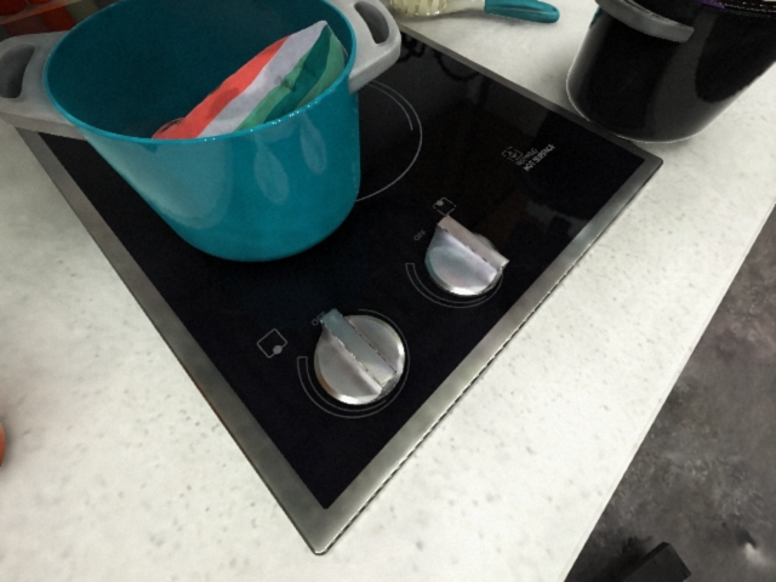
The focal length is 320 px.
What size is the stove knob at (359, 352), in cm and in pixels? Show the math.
Physical size ≈ 4.1 cm
Endpoints: (349, 403), (367, 315)
Size in the image = √((367 − 349)² + (403 − 315)²) = 90 px
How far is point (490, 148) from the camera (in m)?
0.218
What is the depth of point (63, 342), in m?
0.155
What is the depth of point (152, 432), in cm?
13.7
